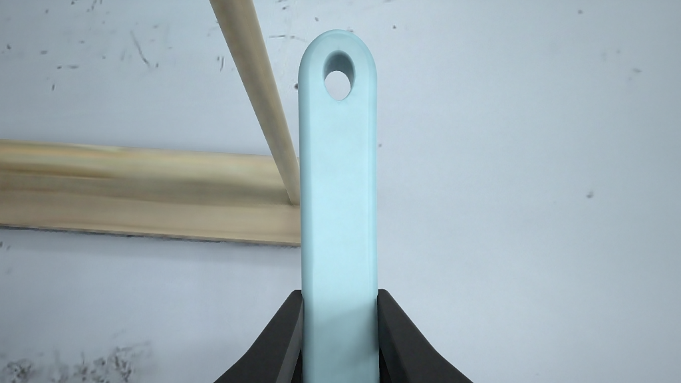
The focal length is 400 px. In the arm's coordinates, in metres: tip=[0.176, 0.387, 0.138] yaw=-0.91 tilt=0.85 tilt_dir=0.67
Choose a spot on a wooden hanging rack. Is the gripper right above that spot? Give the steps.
Wooden hanging rack: at (259, 197)
Where the gripper would land: (341, 330)
Error right in the picture ≈ -0.071 m
Error up in the picture ≈ 0.108 m
Picture right, in the arm's axes = (cos(yaw), sin(yaw)) = (cos(-0.91), sin(-0.91)) = (0.614, -0.790)
Picture up, in the arm's axes = (-sin(yaw), cos(yaw)) = (0.790, 0.614)
Move = error right · picture right + error up · picture up = -0.071 · (0.614, -0.790) + 0.108 · (0.790, 0.614) = (0.042, 0.122) m
Target = tip + move = (0.176, 0.387) + (0.042, 0.122) = (0.218, 0.509) m
Distance to move = √(0.042² + 0.122²) = 0.129 m
Lined up (within 0.02 m)? 0.129 ≥ 0.02, so no
